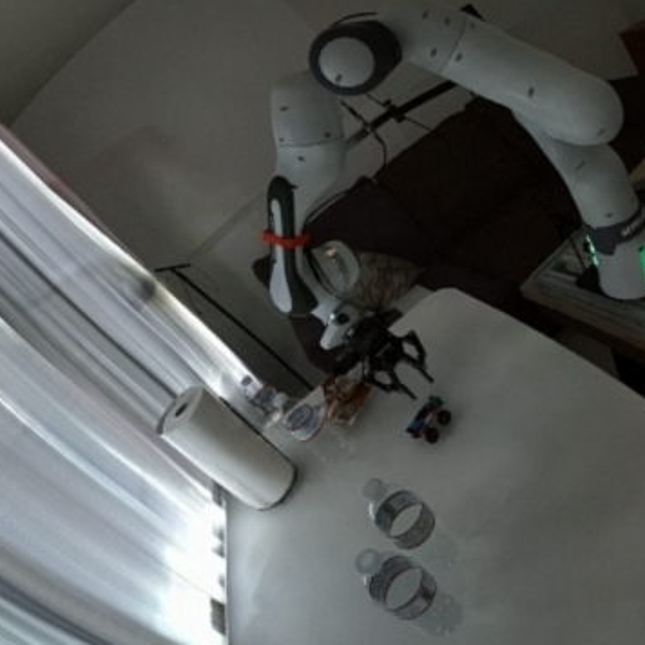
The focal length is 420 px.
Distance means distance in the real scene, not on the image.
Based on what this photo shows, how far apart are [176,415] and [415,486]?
0.479 m

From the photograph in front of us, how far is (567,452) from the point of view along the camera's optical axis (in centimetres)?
50.7

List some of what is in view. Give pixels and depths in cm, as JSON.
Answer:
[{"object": "water bottle", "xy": [330, 442], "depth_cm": 78.6}, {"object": "white paper towel roll", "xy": [267, 473], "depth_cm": 81.1}]

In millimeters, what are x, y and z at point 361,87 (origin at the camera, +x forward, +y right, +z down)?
(496, 56, -308)

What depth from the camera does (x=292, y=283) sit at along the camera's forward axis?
0.711 meters

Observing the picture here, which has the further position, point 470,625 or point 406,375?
point 406,375

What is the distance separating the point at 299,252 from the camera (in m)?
0.695

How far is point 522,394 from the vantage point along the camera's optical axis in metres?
0.648

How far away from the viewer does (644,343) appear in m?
0.599

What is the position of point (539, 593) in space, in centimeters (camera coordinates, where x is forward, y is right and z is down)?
(37.9, 26.8, 30.0)

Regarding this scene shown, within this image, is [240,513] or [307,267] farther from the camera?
[240,513]

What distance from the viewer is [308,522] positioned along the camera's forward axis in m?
0.735

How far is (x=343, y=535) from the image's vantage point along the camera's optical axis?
25.84 inches

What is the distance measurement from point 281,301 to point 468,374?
37.7cm

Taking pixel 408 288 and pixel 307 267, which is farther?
pixel 408 288

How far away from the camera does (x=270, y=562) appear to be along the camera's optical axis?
70.5 centimetres

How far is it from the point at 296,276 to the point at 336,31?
39.5cm

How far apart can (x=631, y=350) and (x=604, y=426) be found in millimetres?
270
